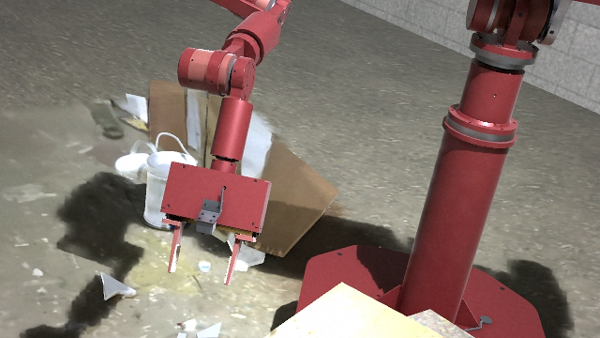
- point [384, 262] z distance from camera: 1.8 m.
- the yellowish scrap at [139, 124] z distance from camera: 2.9 m.
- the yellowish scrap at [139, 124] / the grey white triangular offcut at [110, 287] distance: 1.1 m.
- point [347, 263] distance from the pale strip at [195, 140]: 1.3 m.
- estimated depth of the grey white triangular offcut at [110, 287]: 1.9 m.
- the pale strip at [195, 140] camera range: 2.8 m.
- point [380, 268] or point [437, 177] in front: Point [437, 177].
